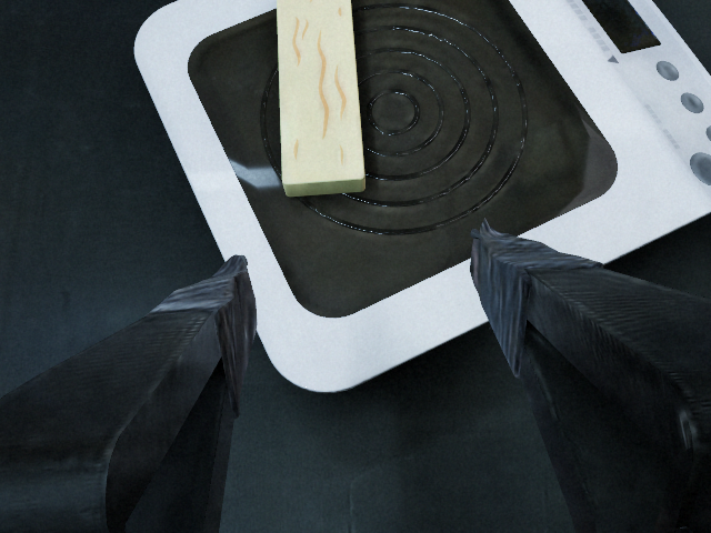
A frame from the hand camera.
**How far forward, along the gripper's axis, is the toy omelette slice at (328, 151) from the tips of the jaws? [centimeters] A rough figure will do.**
8 cm.

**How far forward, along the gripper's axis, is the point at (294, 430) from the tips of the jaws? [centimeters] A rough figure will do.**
4 cm.

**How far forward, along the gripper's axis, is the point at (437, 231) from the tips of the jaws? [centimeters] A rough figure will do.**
6 cm.

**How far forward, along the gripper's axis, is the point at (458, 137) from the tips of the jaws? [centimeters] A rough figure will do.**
9 cm.

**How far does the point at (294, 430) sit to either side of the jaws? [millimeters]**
19 mm to the left.

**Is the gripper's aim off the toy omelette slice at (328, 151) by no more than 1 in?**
Yes.

